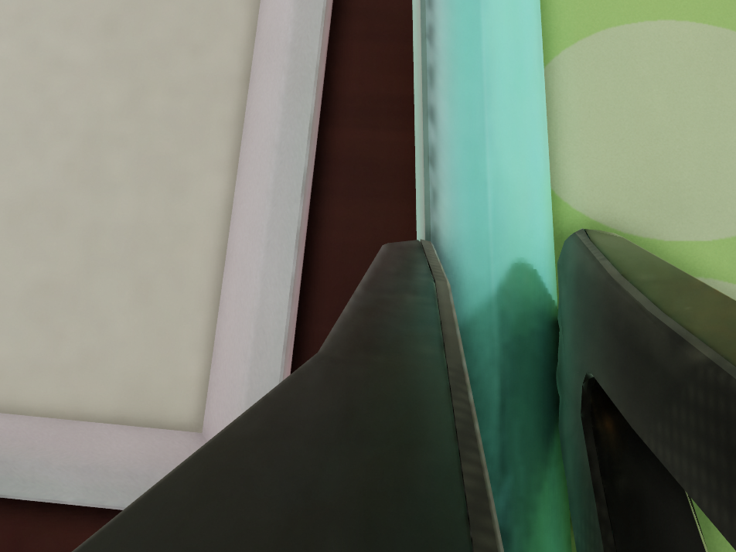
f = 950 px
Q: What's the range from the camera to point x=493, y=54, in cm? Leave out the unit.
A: 9.7
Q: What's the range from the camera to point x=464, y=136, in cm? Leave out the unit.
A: 9.4
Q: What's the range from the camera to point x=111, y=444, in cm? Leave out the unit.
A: 16.8
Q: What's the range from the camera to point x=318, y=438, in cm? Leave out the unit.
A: 4.6
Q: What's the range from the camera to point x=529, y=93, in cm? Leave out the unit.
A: 10.2
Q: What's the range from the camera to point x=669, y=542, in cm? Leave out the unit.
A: 7.9
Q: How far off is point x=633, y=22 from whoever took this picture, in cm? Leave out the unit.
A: 10.8
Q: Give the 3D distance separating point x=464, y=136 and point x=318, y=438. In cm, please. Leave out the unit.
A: 5.4
